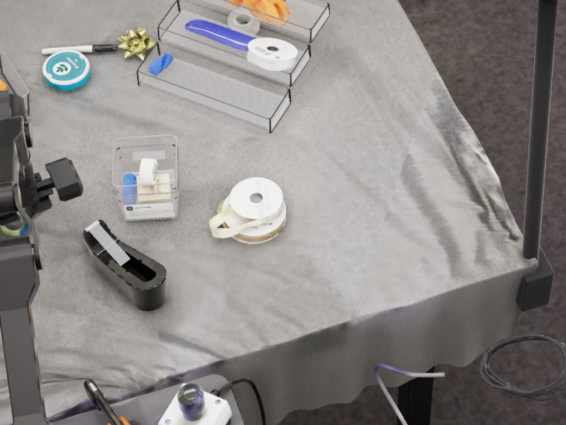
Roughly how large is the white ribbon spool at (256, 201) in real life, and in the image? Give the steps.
Real size ≈ 10.8 cm
Edges: (216, 215), (282, 193)
Size in the image = sqrt((282 - 216)^2 + (215 - 193)^2) = 70 px
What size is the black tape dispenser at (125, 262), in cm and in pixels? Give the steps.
Real size ≈ 16.4 cm
Edges: (88, 225), (164, 301)
Size in the image = sqrt((164 - 88)^2 + (301 - 225)^2) = 107 px
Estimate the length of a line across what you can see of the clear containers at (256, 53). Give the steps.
Real size ≈ 27.0 cm
Edges: (162, 19), (311, 73)
Size in the image = sqrt((311 - 162)^2 + (73 - 19)^2) = 158 px
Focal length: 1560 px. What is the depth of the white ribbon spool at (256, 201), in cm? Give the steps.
Distance from the camera = focal length * real size / size in the image = 1560 * 10.8 / 70 = 240.7 cm
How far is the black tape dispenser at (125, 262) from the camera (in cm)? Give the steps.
Distance from the camera = focal length * real size / size in the image = 1560 * 16.4 / 107 = 239.1 cm
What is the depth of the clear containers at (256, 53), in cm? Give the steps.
Distance from the camera = focal length * real size / size in the image = 1560 * 27.0 / 158 = 266.6 cm
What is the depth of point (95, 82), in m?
2.615
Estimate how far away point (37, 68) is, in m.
2.634
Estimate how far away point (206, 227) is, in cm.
242.7
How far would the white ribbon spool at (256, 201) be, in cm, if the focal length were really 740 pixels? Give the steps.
Distance from the camera = focal length * real size / size in the image = 740 * 10.8 / 70 = 114.2 cm
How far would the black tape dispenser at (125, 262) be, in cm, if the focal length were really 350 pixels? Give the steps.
Distance from the camera = focal length * real size / size in the image = 350 * 16.4 / 107 = 53.6 cm
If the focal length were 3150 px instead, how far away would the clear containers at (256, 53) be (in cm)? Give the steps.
Distance from the camera = focal length * real size / size in the image = 3150 * 27.0 / 158 = 538.3 cm
